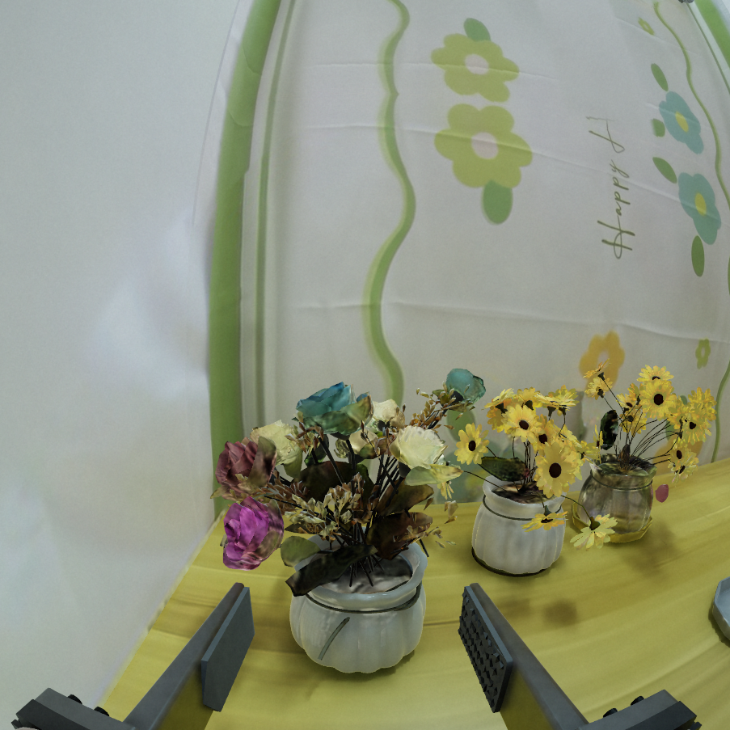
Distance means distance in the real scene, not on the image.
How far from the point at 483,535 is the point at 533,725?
272mm

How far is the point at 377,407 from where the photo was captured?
291mm

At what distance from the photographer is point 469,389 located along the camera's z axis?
0.27 m

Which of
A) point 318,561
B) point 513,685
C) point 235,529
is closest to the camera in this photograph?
point 513,685

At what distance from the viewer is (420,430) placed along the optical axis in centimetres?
21.1

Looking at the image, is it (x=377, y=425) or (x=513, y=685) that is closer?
(x=513, y=685)

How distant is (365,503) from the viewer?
0.21 m

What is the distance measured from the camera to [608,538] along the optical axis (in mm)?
207

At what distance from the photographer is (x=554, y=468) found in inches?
9.17

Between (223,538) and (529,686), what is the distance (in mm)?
174

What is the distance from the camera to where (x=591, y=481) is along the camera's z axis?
1.177ft

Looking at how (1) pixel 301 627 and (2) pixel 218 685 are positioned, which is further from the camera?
(1) pixel 301 627

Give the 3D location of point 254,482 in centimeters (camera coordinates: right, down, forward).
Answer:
(-5.7, 6.1, 18.3)

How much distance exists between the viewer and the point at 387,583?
0.652 feet

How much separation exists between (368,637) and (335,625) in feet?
0.07

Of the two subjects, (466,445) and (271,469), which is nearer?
(271,469)

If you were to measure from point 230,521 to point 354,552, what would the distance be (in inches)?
2.62

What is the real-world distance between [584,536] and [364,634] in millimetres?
168

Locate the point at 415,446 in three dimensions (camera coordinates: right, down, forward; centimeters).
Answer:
(2.7, 4.3, 19.3)

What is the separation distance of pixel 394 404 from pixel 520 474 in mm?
133

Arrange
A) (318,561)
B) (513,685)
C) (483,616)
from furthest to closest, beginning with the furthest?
(318,561) > (483,616) > (513,685)

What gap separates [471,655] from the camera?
0.343 feet

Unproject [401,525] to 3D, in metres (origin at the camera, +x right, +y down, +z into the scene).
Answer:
(0.022, 0.096, 0.210)
